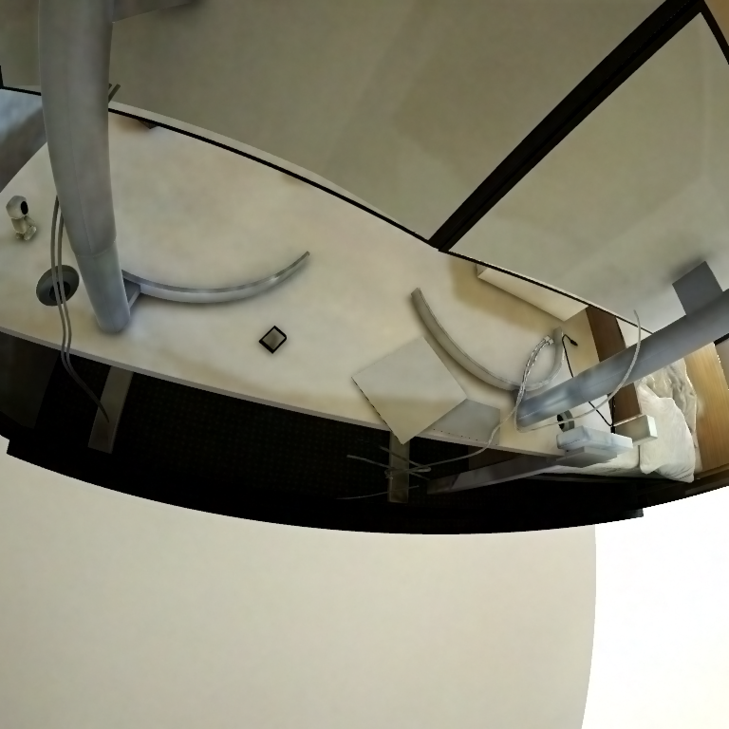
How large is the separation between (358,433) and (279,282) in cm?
107.8

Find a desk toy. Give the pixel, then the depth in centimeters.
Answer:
[20,210], 29.7 centimeters

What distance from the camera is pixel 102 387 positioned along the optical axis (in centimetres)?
110.0

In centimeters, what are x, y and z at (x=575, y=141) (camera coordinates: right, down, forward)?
(17.4, -18.4, 22.8)

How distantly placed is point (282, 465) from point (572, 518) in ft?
5.793

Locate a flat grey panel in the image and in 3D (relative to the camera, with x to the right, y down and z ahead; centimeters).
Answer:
(474, 426), at (17.0, 9.7, 54.7)

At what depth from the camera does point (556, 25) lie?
0.142 meters

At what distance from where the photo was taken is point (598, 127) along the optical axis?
20.9 centimetres

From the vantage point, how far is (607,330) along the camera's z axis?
901mm

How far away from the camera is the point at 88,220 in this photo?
0.213m

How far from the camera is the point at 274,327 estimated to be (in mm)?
465

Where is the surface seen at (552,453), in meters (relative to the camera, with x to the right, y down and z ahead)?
(0.354, 0.167, 0.611)

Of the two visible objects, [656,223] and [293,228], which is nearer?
[656,223]

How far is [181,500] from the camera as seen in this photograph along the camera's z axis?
1.090m

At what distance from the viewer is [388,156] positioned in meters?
0.267

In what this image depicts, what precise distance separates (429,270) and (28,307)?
2.123 ft

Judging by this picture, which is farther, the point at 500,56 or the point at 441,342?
the point at 441,342

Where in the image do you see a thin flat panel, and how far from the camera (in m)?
(420, 391), 0.525 m

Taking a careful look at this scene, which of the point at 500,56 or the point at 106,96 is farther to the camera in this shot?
the point at 500,56

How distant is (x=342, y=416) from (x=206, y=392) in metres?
0.997
